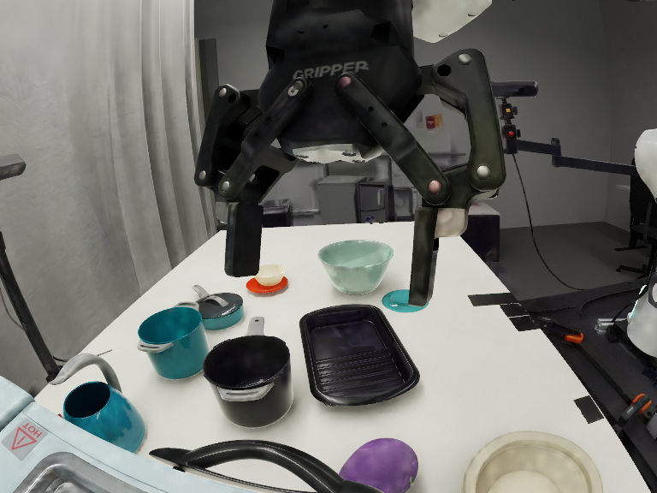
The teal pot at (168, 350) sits 0.436 m from the camera.
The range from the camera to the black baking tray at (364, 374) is 0.466 m.
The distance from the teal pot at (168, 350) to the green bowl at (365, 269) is 0.395 m.
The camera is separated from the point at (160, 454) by 0.142 m.
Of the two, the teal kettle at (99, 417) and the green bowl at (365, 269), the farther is the green bowl.
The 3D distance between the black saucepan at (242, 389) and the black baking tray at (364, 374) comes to 0.199 m.
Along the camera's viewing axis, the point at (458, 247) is 0.941 m out.
